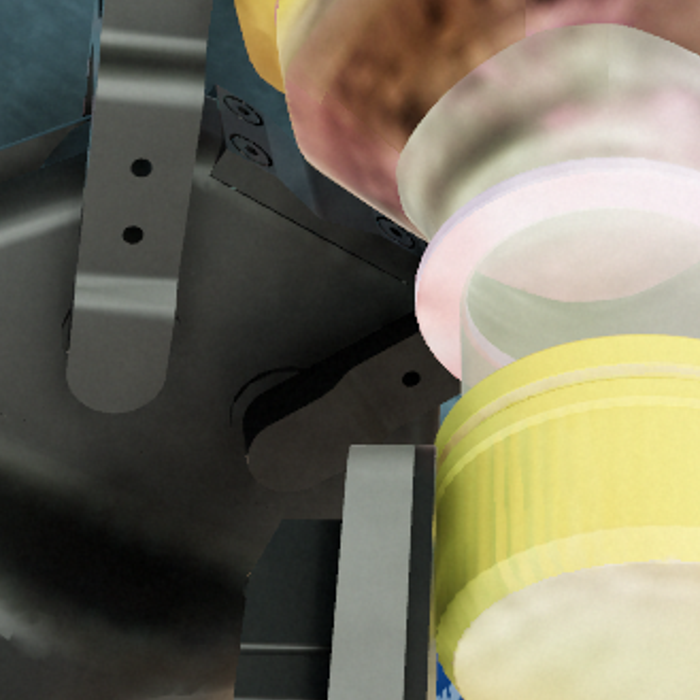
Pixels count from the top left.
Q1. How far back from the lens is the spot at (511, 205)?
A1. Approximately 123mm.

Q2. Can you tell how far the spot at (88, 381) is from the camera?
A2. The depth is 189mm.

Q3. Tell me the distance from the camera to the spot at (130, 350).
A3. Somewhere near 187mm.

